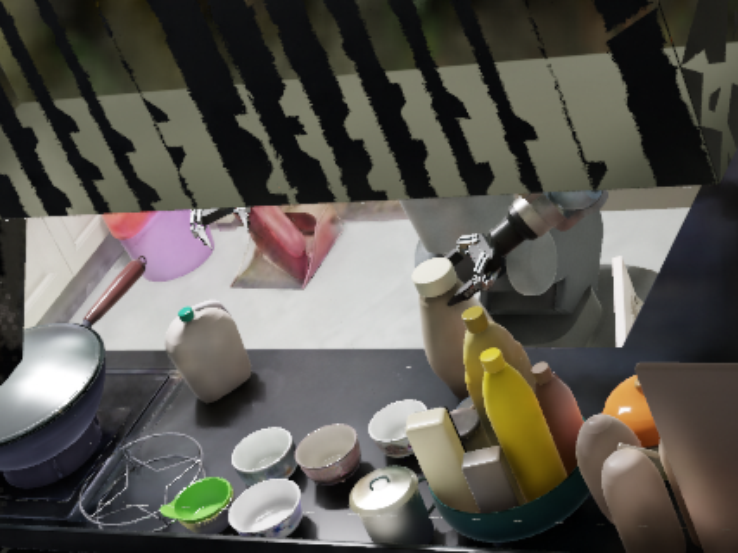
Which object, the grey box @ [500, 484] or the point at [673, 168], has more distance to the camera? grey box @ [500, 484]
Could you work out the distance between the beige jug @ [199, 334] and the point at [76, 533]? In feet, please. 1.4
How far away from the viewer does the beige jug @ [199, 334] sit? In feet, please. 13.2
